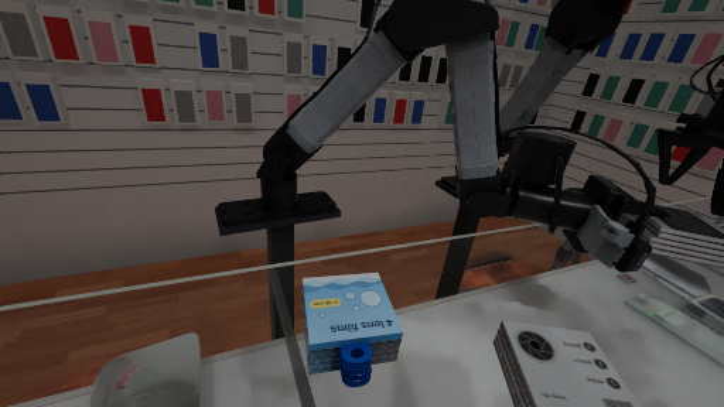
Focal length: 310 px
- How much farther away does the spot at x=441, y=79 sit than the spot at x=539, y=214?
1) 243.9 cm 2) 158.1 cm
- 2
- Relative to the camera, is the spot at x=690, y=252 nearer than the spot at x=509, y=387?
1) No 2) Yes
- 1
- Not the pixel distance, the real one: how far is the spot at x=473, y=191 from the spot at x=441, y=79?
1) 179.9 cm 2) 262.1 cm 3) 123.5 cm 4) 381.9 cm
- 1
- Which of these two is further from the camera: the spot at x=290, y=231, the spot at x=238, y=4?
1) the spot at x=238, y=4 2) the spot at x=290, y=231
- 1
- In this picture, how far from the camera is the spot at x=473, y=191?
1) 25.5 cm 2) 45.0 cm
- 2
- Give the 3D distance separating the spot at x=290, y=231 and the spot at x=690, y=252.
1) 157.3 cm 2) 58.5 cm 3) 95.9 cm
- 2
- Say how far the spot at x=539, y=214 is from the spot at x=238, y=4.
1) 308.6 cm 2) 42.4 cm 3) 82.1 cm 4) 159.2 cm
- 4
